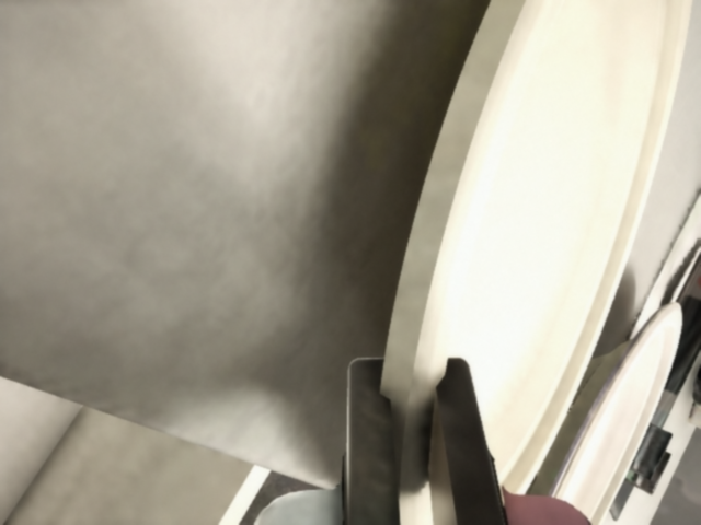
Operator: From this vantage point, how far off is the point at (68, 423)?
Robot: 299 mm
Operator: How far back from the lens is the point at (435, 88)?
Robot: 133 mm
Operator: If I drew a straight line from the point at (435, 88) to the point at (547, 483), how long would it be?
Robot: 194 mm
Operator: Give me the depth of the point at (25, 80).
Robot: 70 mm
